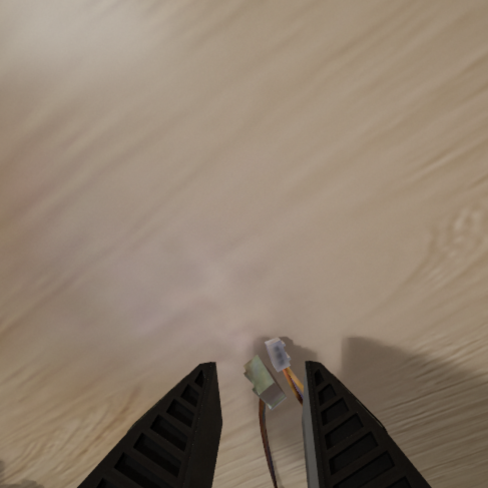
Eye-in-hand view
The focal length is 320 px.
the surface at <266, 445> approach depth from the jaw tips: 0.7 inches
